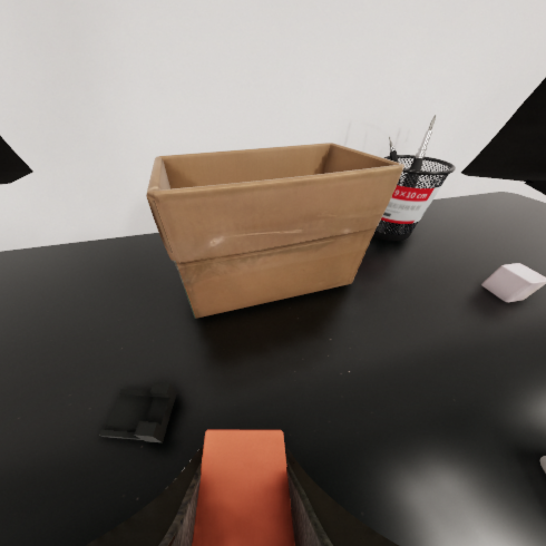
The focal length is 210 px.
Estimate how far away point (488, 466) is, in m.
0.140
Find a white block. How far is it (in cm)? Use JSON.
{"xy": [507, 288], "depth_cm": 23.7}
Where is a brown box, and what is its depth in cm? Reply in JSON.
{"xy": [220, 202], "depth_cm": 13.7}
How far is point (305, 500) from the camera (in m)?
0.062
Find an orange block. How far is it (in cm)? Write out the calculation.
Pixel: (240, 507)
Edges: (198, 495), (289, 495)
Size in the image = 289 - 198 = 91 px
Real size: about 3.3 cm
Distance from the camera = focal length * real size / size in the image = 210 * 3.3 / 91 = 7.6 cm
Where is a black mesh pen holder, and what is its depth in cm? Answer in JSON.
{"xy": [405, 198], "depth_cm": 29.1}
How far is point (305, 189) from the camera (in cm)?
14.9
